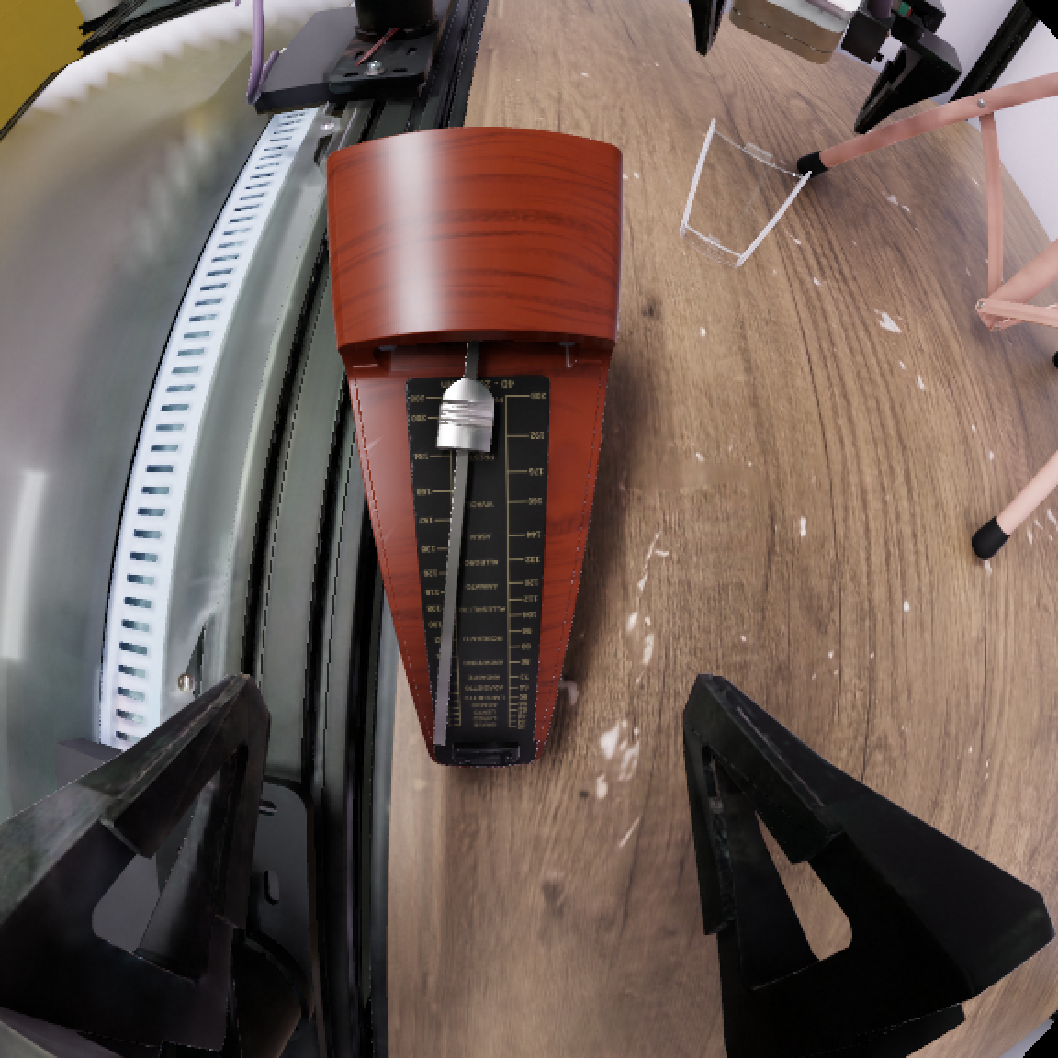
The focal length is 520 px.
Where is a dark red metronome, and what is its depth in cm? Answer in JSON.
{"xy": [434, 270], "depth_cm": 12.3}
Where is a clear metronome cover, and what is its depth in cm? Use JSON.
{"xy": [715, 204], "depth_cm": 24.9}
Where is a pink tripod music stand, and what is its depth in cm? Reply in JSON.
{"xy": [994, 315], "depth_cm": 19.7}
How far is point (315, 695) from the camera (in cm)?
20.3
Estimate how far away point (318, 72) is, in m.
0.263
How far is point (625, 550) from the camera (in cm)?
20.8
